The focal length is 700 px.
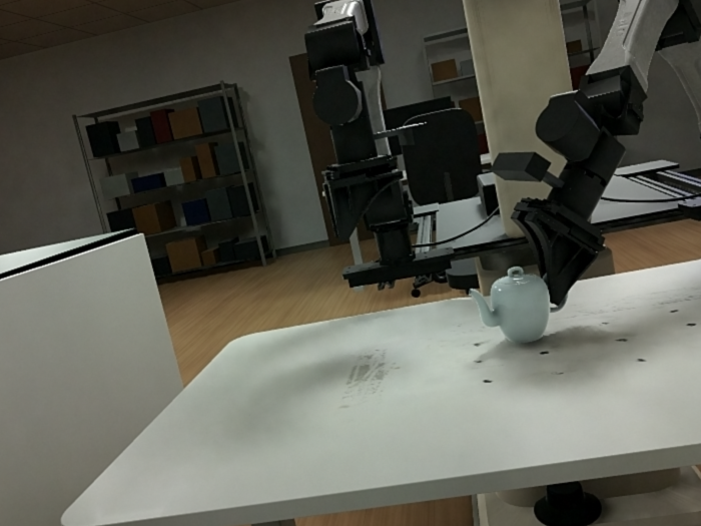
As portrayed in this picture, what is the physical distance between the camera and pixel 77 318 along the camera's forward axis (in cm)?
154.1

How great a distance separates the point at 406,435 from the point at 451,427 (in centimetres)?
4.3

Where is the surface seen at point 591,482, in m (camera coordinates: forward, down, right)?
(1.484, 0.469, 0.516)

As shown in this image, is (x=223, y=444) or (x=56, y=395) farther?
(x=56, y=395)

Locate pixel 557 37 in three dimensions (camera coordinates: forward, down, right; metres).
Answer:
(1.234, -0.403, 0.370)

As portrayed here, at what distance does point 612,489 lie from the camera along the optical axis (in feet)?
4.859

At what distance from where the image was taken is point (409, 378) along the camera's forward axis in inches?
32.10

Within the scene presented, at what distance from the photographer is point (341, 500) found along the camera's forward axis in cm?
58.2

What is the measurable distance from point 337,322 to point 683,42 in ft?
2.206

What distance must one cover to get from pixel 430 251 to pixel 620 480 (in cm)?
68.5

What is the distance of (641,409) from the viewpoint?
24.08 inches

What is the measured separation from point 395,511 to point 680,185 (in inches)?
45.38

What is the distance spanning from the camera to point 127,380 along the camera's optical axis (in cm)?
171.0

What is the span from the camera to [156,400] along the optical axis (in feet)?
6.044

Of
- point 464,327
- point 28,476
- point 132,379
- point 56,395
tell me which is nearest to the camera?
point 464,327

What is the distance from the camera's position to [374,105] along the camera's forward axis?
1.154m

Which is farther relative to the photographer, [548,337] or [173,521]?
[548,337]
